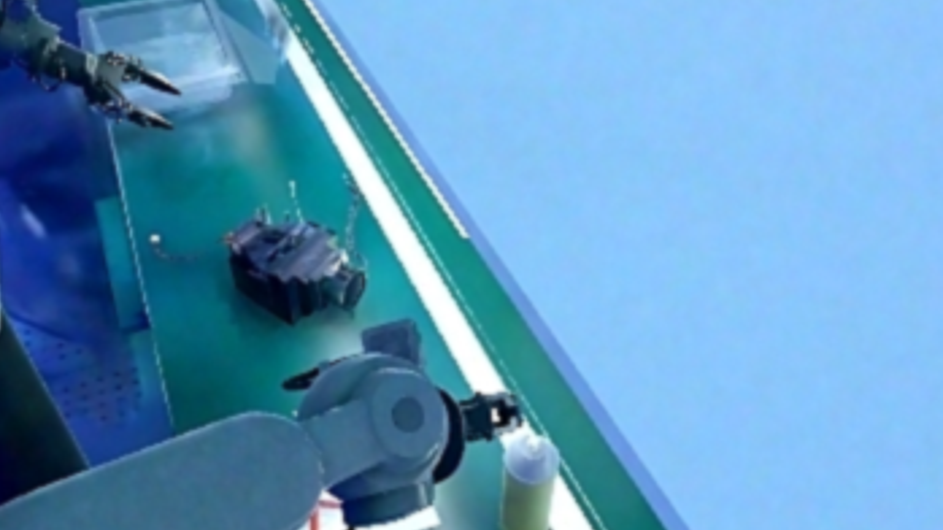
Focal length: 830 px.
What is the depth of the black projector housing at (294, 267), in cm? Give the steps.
Physical span: about 16.5 cm
Opposite edges: (257, 305), (332, 230)
Span in the image = sqrt((332 - 257)^2 + (305 - 230)^2) = 106 px
Distance from the camera = focal length * physical span / span in the image = 830 * 16.5 / 106 = 129.2 cm
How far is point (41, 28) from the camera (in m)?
1.088
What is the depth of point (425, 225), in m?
1.481
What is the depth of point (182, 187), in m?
1.545
